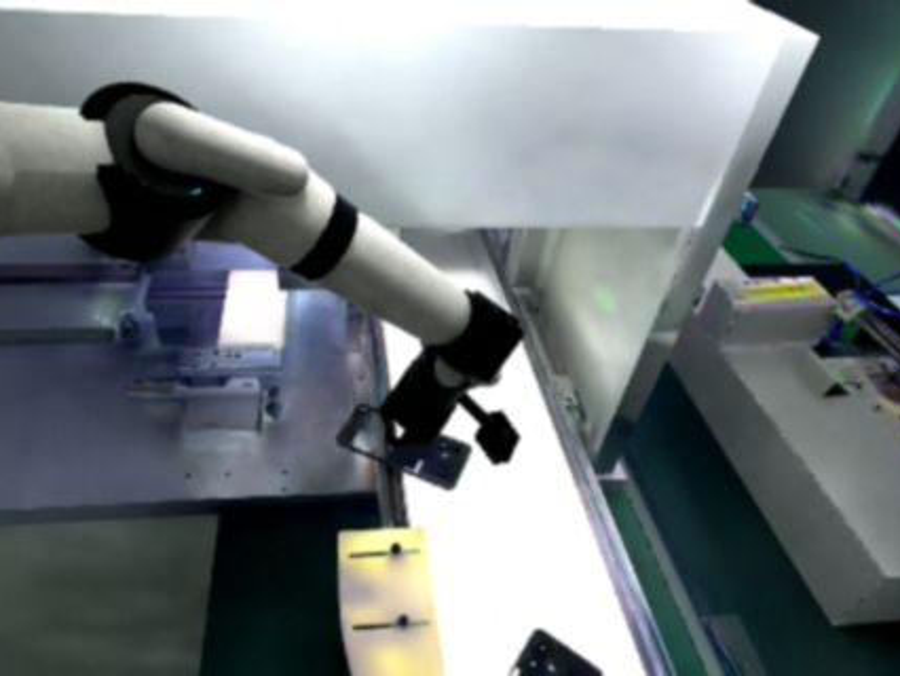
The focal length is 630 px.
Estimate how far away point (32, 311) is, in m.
1.11
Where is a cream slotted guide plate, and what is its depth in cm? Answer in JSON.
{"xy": [415, 617], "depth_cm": 64.2}
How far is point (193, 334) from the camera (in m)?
0.95
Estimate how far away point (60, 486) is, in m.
0.84
